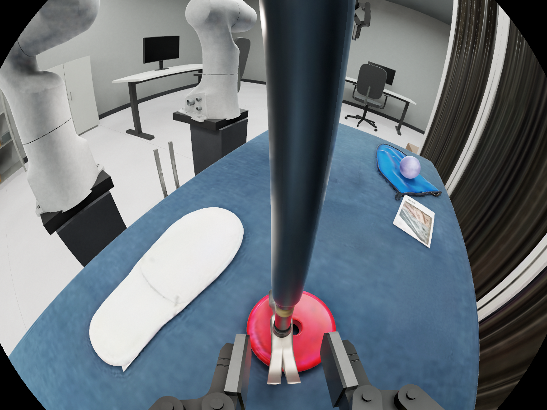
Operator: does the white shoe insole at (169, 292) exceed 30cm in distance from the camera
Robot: No.
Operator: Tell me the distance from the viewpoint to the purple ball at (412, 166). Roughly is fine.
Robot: It's roughly 45cm from the lens.
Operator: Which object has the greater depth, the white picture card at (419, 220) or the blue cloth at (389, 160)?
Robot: The blue cloth is deeper.
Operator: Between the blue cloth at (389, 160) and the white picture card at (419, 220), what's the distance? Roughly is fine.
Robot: About 24cm apart.
